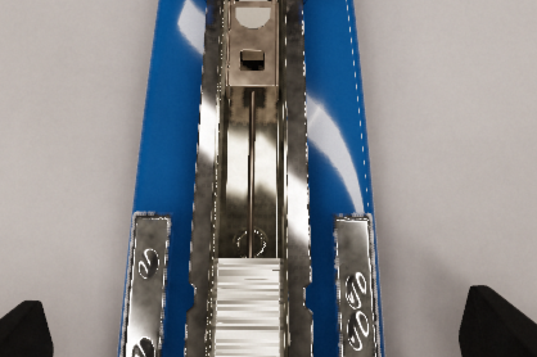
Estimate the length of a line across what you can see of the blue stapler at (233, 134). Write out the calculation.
Actual size ≈ 5.4 cm
Opposite edges: (140, 134), (367, 134)
Size in the image = 367 - 140 = 227 px
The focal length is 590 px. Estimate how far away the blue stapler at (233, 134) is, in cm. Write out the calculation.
Distance from the camera = focal length × actual size / size in the image = 590 × 5.4 / 227 = 14.0 cm
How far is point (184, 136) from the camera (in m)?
0.140
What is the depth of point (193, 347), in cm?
11.3
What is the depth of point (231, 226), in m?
0.121
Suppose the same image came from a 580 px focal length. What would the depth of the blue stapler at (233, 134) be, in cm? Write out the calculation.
Distance from the camera = focal length × actual size / size in the image = 580 × 5.4 / 227 = 13.8 cm
